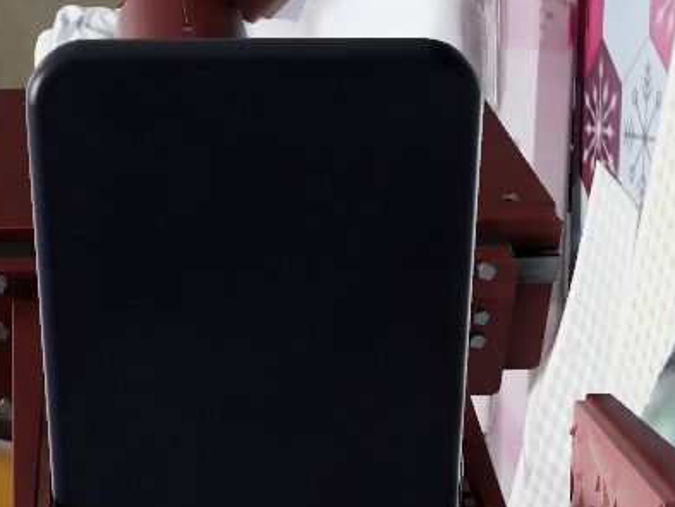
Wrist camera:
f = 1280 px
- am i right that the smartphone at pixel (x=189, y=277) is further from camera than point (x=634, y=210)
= No.
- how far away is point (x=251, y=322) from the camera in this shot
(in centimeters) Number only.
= 21.1
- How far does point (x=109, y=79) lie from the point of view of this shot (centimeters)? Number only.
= 19.4
